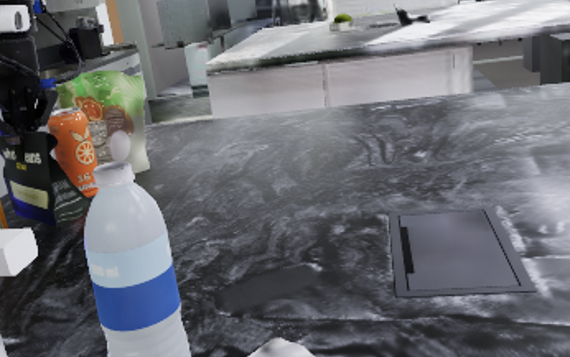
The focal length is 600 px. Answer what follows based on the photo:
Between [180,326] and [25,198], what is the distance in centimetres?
52.8

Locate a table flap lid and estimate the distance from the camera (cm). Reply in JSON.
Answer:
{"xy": [442, 237], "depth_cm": 72.3}

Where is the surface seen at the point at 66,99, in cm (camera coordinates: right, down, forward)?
(-41.5, -15.0, 112.5)

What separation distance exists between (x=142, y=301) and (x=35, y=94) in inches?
21.91

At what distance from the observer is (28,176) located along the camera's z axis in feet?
2.882

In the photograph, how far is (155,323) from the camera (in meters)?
0.454

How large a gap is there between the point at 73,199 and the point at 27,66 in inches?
8.17

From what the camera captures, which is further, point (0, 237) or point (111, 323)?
point (111, 323)

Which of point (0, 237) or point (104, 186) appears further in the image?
point (104, 186)

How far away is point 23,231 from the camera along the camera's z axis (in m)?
0.176

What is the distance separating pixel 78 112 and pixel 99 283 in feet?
2.088

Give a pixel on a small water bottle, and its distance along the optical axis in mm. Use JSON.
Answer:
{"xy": [154, 318], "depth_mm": 453}

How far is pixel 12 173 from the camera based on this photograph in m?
0.907

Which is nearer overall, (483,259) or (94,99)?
(483,259)

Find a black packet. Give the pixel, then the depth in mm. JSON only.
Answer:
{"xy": [48, 191], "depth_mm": 867}

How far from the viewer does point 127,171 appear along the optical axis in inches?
17.31

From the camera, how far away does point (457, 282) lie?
0.621 m

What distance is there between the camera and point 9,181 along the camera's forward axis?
923mm

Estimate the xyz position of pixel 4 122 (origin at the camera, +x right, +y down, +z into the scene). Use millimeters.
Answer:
(-401, -80, 844)

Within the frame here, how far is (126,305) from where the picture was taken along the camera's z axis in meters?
0.443
